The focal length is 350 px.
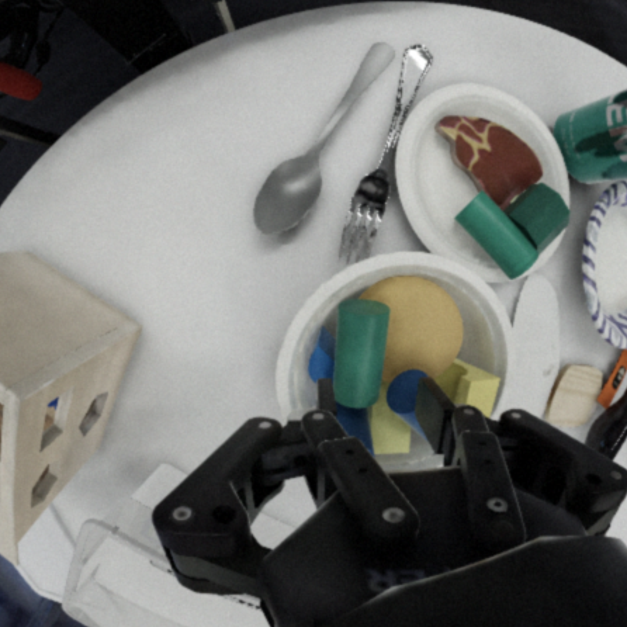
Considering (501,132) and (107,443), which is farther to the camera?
(107,443)

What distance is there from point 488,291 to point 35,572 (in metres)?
0.703

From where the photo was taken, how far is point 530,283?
24.7 cm

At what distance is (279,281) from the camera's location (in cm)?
24.7

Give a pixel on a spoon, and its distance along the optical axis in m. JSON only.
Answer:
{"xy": [298, 173], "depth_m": 0.229}

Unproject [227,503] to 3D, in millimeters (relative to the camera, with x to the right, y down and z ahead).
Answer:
(-21, 45, 73)

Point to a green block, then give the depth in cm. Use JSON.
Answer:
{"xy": [548, 221], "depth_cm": 19.8}

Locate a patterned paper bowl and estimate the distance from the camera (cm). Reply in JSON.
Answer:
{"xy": [623, 267], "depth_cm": 24.4}

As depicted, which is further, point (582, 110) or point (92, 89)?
point (92, 89)

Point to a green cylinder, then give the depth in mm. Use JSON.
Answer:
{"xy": [354, 363], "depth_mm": 195}

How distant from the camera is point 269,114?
22.3 centimetres

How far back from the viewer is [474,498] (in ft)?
0.227

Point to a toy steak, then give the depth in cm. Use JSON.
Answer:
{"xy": [511, 160], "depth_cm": 21.5}

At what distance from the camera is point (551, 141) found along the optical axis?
0.689ft

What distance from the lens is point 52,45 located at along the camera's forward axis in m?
0.787

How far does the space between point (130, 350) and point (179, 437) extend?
87 mm

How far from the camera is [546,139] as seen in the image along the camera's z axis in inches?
8.28

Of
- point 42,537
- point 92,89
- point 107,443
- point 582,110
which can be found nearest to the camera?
point 582,110

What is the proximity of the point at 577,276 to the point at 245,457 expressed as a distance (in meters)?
0.308

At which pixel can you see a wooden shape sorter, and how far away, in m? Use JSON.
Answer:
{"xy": [48, 318], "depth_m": 0.177}

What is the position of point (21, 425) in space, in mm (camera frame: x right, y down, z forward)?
(-138, 51, 119)

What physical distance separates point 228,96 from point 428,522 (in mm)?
272

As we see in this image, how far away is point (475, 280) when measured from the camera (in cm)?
18.8
